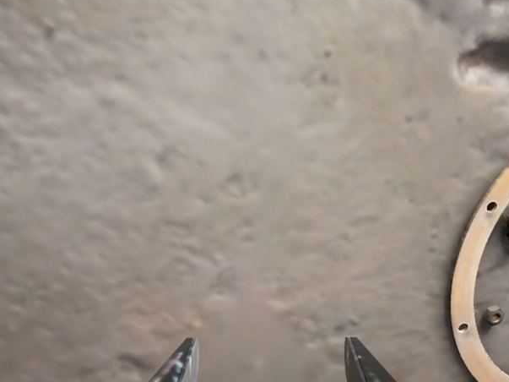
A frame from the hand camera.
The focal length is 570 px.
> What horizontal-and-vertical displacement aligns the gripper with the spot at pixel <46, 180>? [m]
Left by 0.065 metres, up by 0.018 metres.
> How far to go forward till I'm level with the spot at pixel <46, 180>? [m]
0.056 metres.
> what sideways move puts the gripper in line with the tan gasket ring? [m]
Right by 0.070 metres.
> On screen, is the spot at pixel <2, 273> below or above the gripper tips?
Above.
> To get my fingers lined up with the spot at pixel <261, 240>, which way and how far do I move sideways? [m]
Left by 0.003 metres.
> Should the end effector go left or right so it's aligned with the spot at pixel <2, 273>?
Left.
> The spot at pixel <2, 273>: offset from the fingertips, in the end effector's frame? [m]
Left by 0.081 metres, down by 0.010 metres, forward by 0.053 metres.
